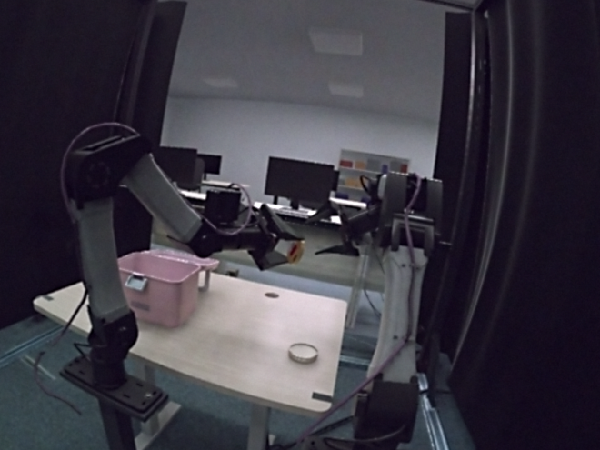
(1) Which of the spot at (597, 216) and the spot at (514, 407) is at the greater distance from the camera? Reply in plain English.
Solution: The spot at (514, 407).
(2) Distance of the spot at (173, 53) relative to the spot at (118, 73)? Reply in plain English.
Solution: It's about 40.4cm.
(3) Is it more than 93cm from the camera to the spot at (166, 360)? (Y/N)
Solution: N
